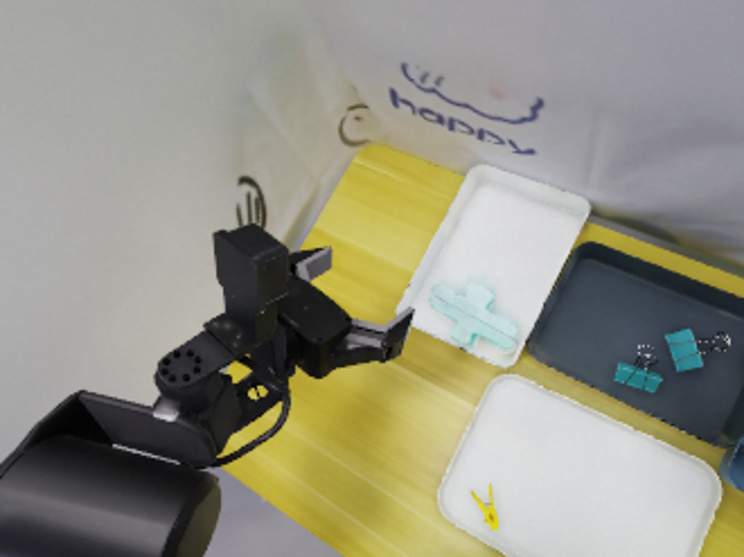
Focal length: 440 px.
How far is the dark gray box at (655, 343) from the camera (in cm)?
57.5
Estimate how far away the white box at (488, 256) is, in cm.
65.8
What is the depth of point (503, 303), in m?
0.662
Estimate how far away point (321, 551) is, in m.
1.374
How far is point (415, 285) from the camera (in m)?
0.678
